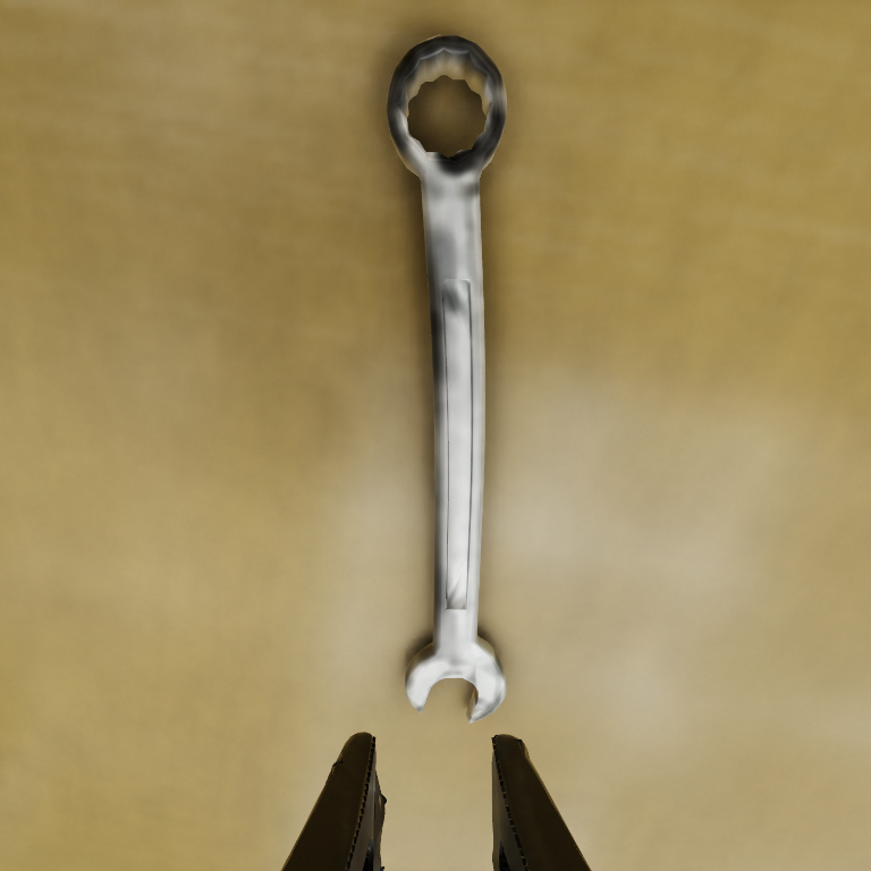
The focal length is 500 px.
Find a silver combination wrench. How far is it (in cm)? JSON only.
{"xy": [459, 593], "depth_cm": 13.9}
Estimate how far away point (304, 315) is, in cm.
12.1
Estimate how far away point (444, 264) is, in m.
0.10
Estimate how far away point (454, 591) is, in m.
0.14
